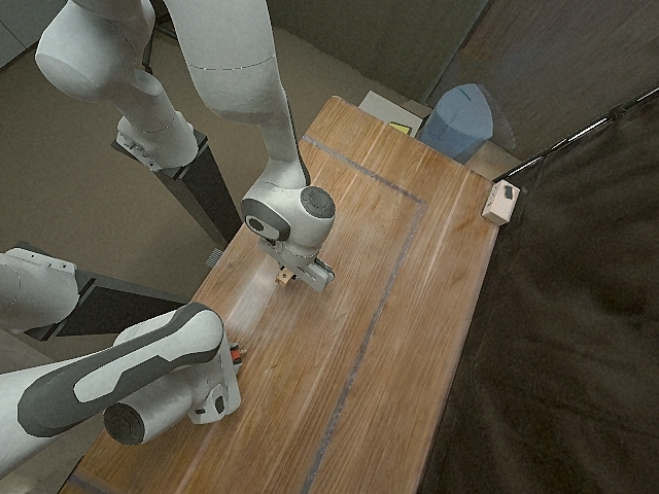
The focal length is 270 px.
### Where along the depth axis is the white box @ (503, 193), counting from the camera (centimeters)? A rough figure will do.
92cm.

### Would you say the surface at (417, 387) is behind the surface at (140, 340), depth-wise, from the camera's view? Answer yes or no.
Yes.

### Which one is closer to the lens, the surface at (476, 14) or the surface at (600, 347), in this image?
The surface at (600, 347).

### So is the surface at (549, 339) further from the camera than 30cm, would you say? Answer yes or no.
Yes.

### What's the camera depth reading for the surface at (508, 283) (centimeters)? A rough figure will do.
79cm.

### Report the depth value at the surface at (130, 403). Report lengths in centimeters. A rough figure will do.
39cm.

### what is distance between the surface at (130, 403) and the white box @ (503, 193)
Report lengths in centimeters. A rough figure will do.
109cm.

